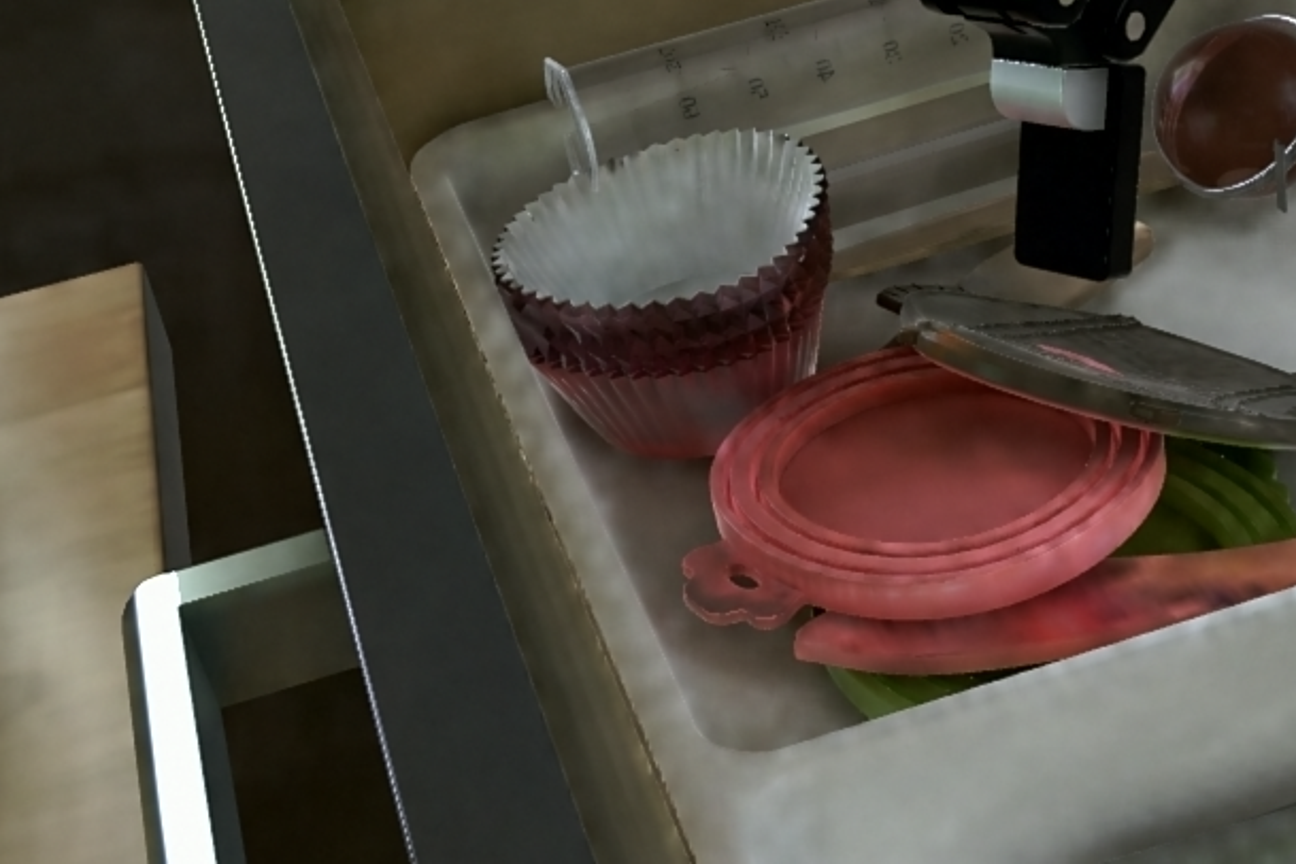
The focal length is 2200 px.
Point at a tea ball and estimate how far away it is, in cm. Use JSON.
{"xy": [1226, 79], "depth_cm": 51.4}
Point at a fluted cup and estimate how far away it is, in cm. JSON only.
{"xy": [743, 235], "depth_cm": 51.0}
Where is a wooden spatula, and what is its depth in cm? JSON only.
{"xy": [990, 211], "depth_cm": 54.5}
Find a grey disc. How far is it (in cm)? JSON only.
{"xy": [1162, 369], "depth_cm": 46.6}
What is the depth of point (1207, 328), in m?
0.49
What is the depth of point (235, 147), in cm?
39.8
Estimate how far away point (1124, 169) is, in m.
0.38
